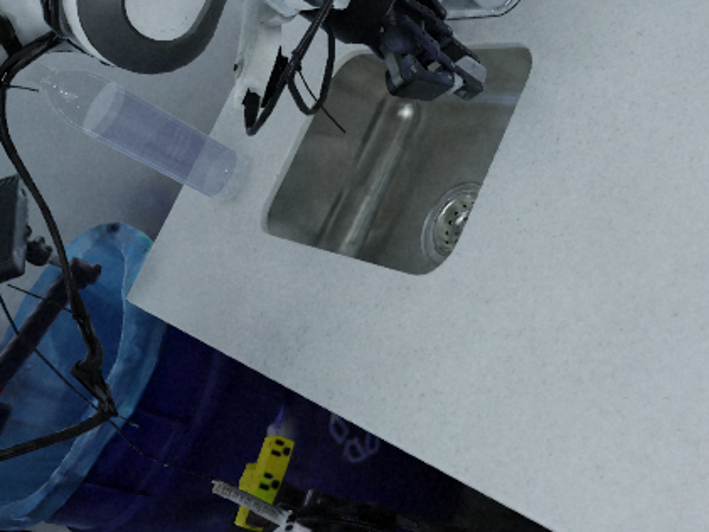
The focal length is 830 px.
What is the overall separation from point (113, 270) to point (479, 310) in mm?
1083

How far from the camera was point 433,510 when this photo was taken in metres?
1.745

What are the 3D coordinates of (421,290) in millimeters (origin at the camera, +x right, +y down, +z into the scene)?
(65, 23, 793)

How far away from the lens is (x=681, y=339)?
563mm

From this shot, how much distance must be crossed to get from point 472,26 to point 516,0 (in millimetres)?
64

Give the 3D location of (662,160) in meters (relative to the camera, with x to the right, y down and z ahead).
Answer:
(0.246, -0.084, 0.635)

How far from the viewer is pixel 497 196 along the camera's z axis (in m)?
0.764

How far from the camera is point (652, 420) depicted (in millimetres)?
557

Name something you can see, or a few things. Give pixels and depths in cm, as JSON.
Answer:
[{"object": "water bottle", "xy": [98, 118], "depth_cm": 103.2}]

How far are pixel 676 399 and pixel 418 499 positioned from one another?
122.7 cm

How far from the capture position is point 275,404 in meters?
1.480

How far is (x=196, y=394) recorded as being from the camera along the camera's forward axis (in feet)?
4.572

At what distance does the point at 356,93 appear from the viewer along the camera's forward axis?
1.147 m

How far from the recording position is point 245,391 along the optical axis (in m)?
1.441

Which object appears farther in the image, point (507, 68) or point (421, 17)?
point (507, 68)

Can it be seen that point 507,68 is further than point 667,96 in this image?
Yes

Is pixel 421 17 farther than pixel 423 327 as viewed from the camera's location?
No

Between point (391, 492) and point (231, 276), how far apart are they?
0.767 m
